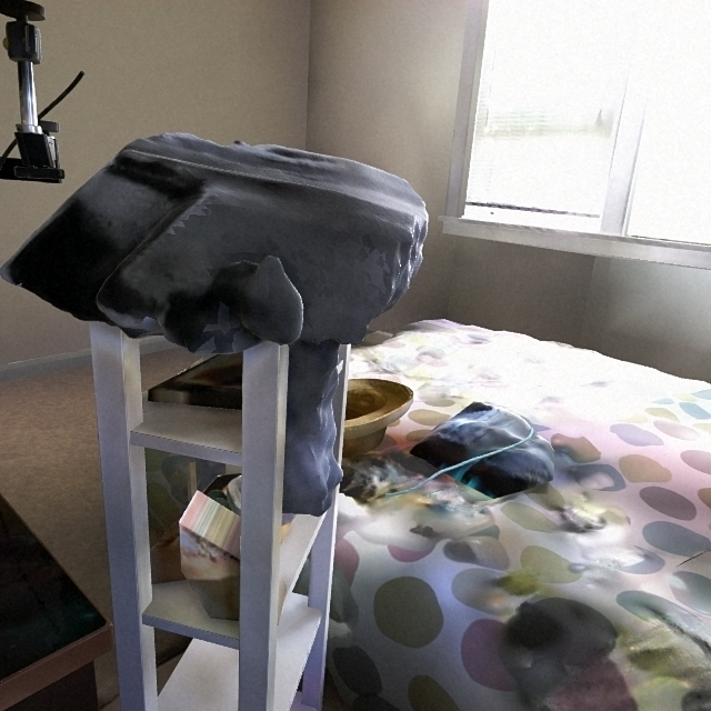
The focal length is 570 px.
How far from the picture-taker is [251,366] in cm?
47.2

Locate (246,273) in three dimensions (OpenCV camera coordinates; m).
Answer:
(-0.078, -0.058, 0.407)

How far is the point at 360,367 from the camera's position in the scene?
80.17 inches

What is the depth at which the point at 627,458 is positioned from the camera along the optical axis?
4.716 ft

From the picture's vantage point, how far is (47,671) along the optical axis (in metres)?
0.328

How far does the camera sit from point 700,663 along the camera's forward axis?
0.816 m

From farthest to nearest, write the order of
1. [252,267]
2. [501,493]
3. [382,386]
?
[382,386] > [501,493] > [252,267]

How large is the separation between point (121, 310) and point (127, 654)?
1.378ft

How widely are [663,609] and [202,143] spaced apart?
3.146ft

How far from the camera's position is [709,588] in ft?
3.312

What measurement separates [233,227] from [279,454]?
0.199 m

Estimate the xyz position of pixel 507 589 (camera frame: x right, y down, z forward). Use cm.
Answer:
(25.7, 39.7, 97.2)

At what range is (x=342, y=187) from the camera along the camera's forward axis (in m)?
0.626

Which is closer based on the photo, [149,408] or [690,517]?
[149,408]

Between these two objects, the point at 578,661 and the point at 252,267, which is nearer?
the point at 252,267

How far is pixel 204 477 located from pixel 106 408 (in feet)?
2.829

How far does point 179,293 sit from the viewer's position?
1.340ft
